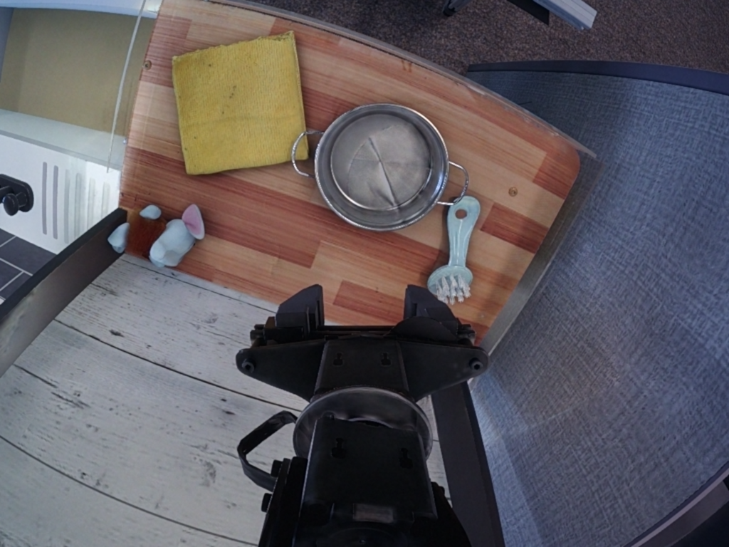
| forward gap from the gripper tips along the gripper's axis to the yellow towel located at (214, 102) | 8.0 cm |
| the light blue brush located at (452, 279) lateral displacement from the fingertips | right 7.6 cm |
| TCP aim correction toward the silver metal pot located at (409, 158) | right 3.7 cm; up 8.5 cm |
| the yellow towel left-right relation to gripper | left |
